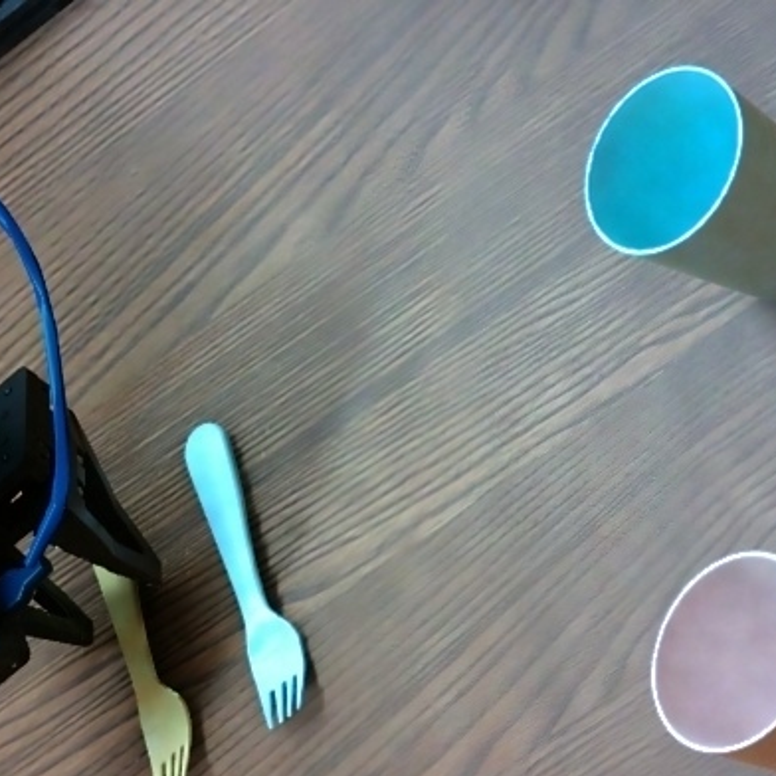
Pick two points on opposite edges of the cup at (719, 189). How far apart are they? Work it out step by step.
True size ≈ 7.0 cm
Edges: (689, 274), (751, 103)
Size in the image = √((751 − 689)² + (274 − 103)²) = 182 px
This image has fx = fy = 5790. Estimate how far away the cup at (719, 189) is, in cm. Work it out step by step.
Depth = focal length × true size / size in the image = 5790 × 7.0 / 182 = 222.7 cm
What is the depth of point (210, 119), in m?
2.505
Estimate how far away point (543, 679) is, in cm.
226.0
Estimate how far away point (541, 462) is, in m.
2.300
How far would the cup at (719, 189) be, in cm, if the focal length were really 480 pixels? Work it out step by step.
Depth = focal length × true size / size in the image = 480 × 7.0 / 182 = 18.5 cm
